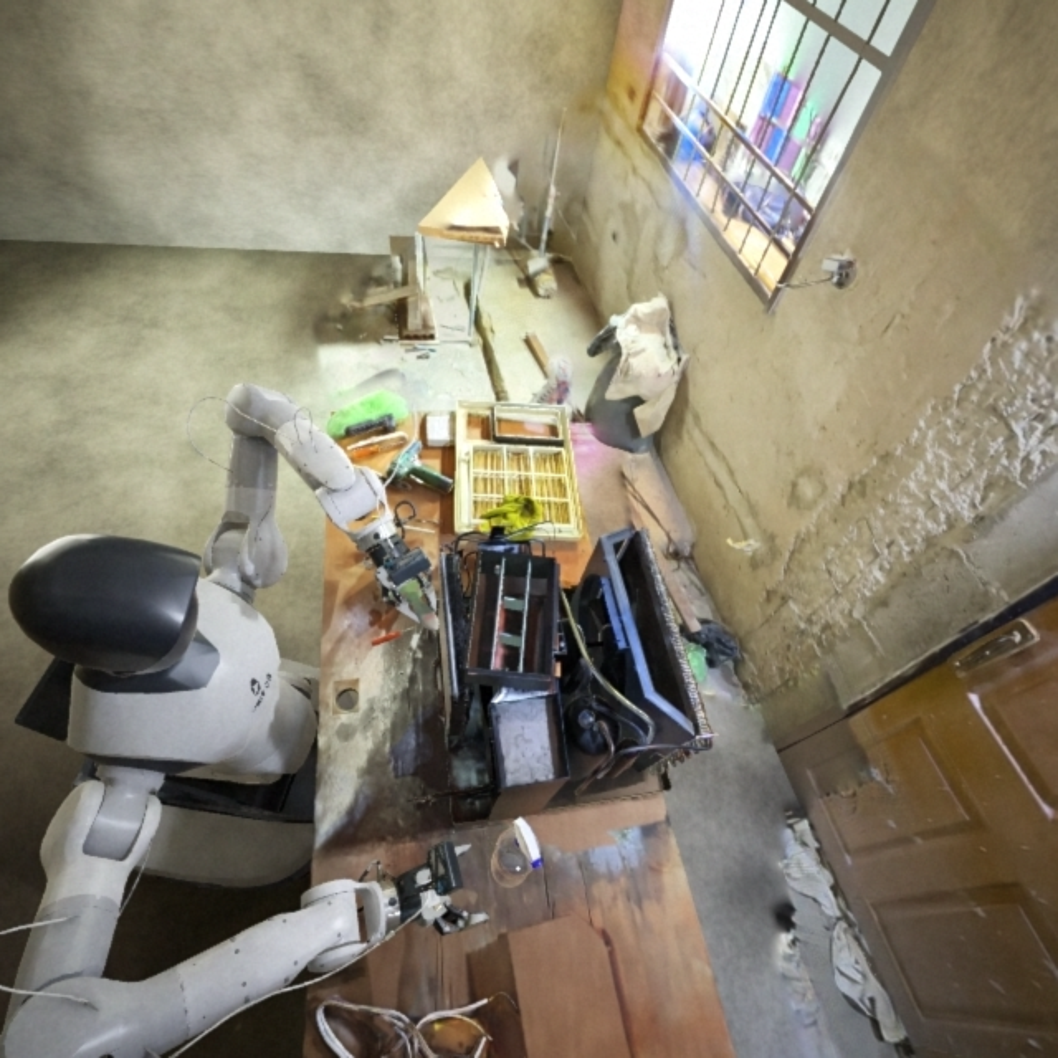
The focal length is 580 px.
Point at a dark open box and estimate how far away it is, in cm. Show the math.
Pixel: (521, 604)
Edges: (509, 687), (525, 554)
Size in the image = √((525 − 509)² + (687 − 554)²) = 134 px
Physical size ≈ 24.9 cm
Depth = focal length × physical size ÷ size in the image = 580 × 24.9 ÷ 134 = 107.8 cm
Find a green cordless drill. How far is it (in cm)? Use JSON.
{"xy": [405, 463], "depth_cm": 172.5}
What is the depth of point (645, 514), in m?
2.761
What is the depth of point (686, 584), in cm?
256.8
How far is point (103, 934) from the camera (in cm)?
75.0
